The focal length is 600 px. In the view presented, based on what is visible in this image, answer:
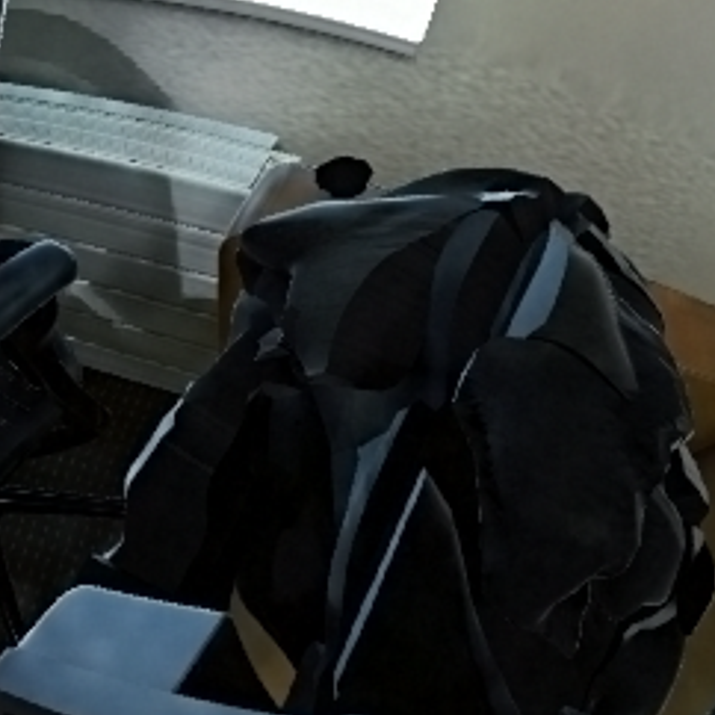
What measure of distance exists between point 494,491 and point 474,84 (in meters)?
0.582

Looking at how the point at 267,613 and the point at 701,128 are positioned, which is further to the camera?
the point at 701,128

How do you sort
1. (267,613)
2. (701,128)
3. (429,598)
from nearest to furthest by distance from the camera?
(429,598)
(267,613)
(701,128)

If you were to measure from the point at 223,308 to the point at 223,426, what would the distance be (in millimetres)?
399

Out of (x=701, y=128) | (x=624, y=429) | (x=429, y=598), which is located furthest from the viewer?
(x=701, y=128)

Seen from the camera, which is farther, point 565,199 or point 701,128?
point 701,128

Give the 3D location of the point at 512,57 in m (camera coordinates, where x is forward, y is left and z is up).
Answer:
(0.565, -0.147, 0.319)

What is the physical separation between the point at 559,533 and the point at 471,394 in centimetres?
4.6

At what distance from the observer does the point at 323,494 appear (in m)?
0.302

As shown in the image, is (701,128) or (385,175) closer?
(701,128)

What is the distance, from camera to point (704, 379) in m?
0.490

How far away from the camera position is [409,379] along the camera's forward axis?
0.830 feet

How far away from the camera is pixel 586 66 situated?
1.798 ft

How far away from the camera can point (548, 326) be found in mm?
150

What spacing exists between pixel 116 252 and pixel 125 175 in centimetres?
13.7

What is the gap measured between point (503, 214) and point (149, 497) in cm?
19.5

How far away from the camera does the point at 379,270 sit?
19.7 centimetres

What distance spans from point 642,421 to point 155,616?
13.2 cm

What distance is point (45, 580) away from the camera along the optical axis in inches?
35.62

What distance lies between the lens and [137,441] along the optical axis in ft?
3.555

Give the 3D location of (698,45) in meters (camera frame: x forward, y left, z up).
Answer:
(0.486, -0.325, 0.332)

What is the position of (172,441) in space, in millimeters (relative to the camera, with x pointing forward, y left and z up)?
(173, 56, -24)

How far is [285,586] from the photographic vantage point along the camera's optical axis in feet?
0.913
